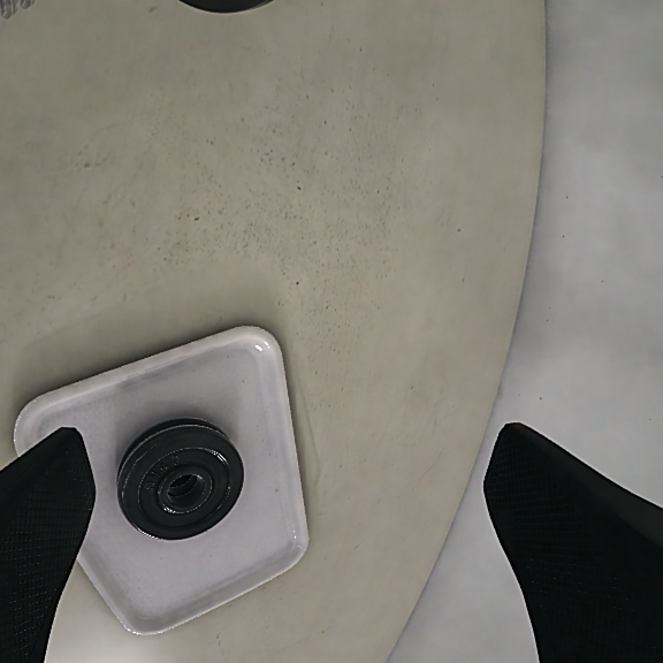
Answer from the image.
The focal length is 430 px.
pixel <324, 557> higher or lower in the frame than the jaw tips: lower
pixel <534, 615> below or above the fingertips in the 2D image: below
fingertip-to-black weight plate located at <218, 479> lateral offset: left: 4.6 cm
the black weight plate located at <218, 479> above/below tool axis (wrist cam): down: 14.4 cm
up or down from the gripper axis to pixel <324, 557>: down
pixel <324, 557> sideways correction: right: 4.8 cm
